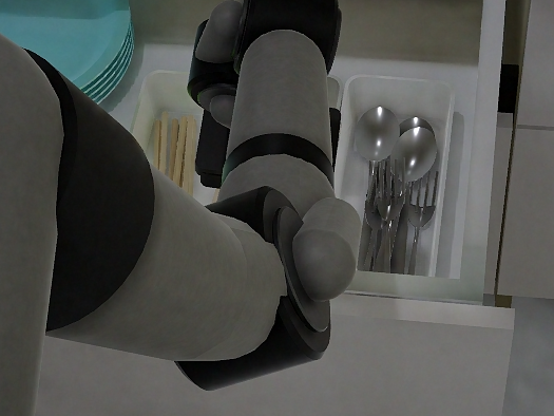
The distance from the camera to point (172, 20) is 144.4 centimeters.
In camera coordinates, point (470, 393) has a depth of 109.8 centimeters.
Looking at point (504, 317) and point (178, 297), what sits nearer the lens is point (178, 297).
In camera coordinates, point (461, 99) has a depth of 136.6 centimeters.
Of point (235, 207) and point (406, 225), the shallower in depth is point (235, 207).
